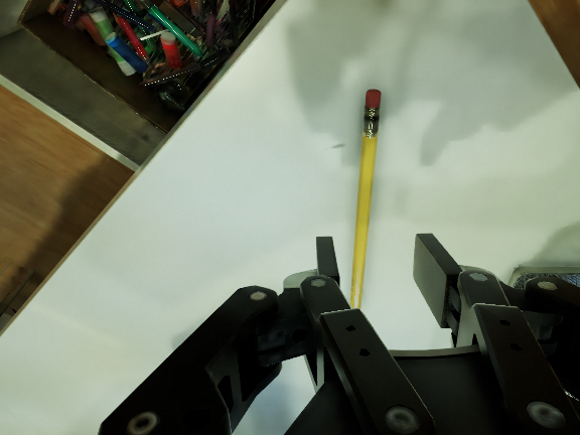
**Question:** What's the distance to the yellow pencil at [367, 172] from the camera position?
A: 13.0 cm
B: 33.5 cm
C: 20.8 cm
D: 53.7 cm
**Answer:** C

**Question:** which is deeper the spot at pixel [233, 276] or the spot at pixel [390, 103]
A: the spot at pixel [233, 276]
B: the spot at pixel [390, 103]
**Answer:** A

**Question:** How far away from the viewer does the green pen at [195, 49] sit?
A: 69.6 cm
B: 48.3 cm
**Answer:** B

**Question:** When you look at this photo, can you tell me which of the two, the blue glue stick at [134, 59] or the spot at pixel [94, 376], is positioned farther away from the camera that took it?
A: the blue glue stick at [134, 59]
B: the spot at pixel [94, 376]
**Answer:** A

